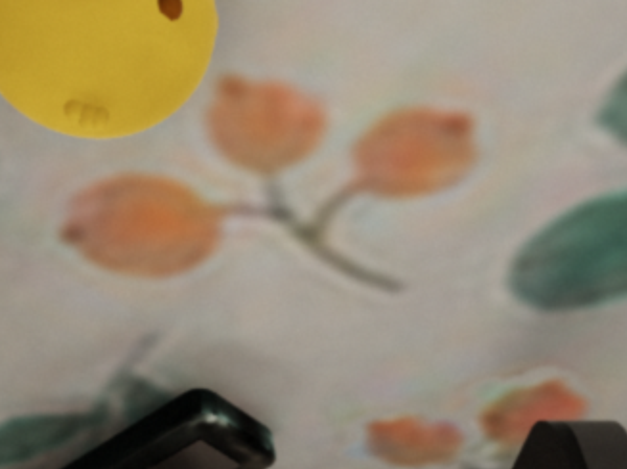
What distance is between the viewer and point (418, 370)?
0.271 meters

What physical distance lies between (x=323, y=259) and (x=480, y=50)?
0.055 metres

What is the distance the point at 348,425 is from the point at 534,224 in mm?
71

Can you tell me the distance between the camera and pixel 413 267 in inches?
9.64

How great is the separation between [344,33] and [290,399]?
102mm

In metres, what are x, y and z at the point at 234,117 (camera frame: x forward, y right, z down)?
(0.209, -0.014, -0.021)

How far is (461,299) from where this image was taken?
25.4cm

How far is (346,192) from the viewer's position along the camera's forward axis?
0.744 feet

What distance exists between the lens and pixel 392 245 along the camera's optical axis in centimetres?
23.9

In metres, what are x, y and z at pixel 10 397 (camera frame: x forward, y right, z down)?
(0.260, -0.067, 0.037)

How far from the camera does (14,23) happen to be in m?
0.152

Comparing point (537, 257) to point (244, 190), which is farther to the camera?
point (537, 257)

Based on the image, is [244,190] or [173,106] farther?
[244,190]

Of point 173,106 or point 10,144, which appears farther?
point 10,144

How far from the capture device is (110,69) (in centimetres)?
15.5

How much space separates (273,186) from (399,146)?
24 millimetres

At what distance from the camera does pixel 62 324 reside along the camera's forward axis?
0.800 ft
